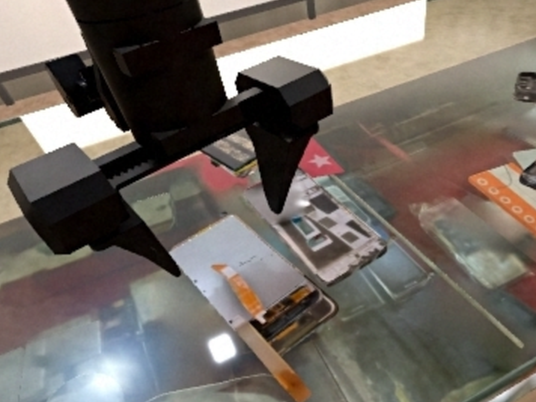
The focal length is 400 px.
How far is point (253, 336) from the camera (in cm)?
27.8
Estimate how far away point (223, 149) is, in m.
0.445
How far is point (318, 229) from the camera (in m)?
0.350
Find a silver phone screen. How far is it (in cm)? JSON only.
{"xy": [289, 288], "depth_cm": 30.8}
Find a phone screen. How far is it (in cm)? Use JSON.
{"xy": [316, 315], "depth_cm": 29.2}
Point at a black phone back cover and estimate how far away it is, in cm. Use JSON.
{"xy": [535, 88], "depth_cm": 48.1}
